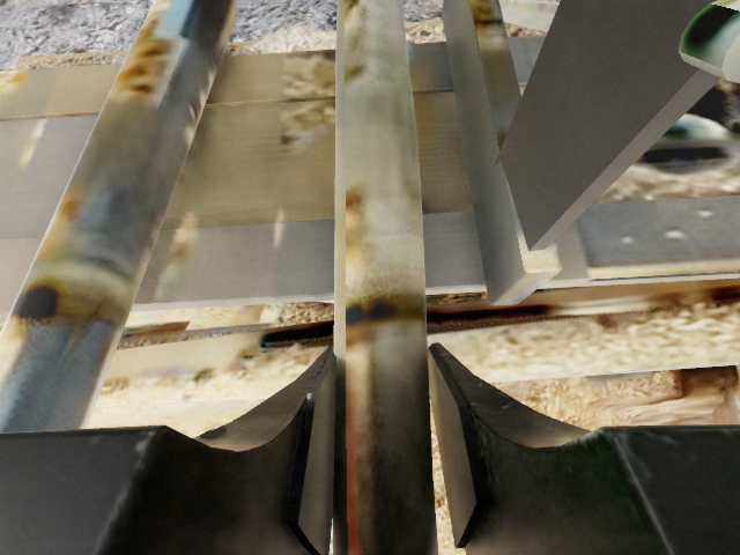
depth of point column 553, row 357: 293 mm
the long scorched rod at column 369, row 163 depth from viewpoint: 141 mm
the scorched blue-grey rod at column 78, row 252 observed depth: 142 mm
